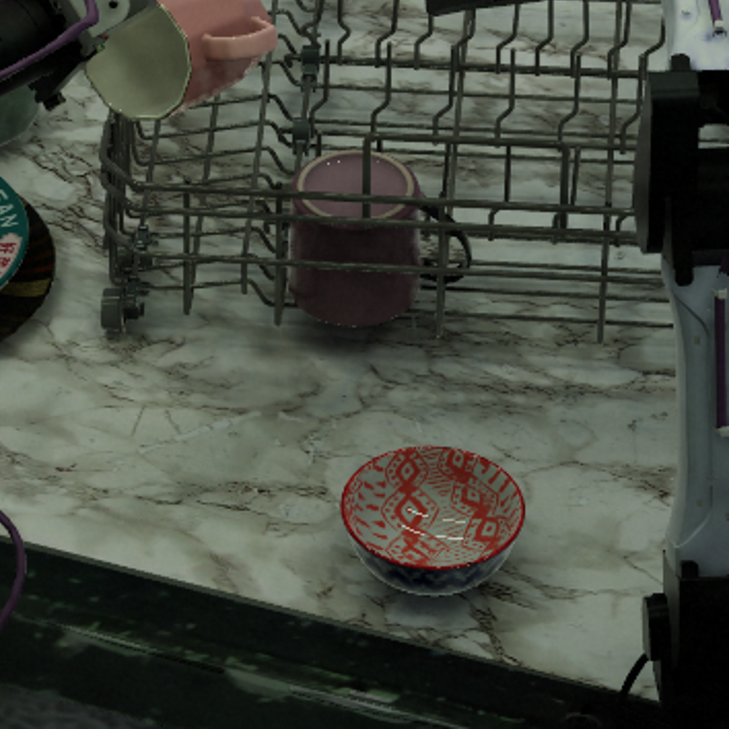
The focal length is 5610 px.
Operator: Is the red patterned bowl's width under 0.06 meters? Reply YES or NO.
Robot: NO.
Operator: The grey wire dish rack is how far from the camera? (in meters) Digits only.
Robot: 3.86
